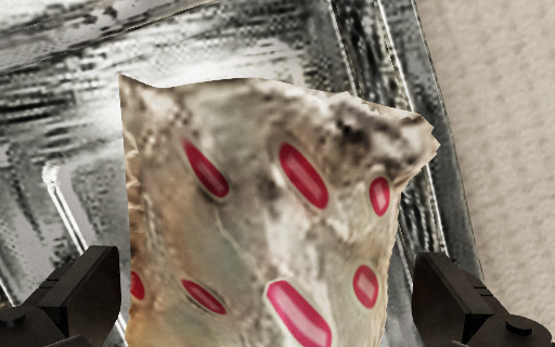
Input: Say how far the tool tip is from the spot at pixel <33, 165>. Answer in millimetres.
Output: Approximately 91 millimetres.
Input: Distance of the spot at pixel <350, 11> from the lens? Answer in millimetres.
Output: Approximately 168 millimetres.
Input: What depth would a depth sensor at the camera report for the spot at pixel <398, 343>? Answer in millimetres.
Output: Approximately 210 millimetres.
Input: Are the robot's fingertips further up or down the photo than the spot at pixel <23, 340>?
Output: Up.
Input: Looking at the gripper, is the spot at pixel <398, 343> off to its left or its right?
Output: Right.
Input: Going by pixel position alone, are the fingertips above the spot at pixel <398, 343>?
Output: Yes.
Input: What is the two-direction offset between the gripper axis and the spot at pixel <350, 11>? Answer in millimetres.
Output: 28 millimetres right, then 77 millimetres up.
